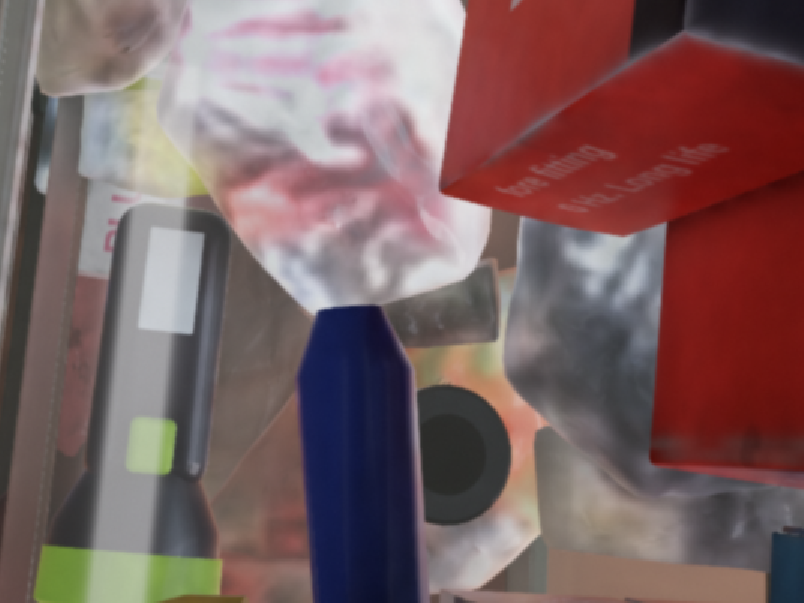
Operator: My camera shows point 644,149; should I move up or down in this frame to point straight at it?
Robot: up
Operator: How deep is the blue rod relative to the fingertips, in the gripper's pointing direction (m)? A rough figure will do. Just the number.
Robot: 0.01
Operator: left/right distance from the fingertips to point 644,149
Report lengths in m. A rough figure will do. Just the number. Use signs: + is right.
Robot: +0.02
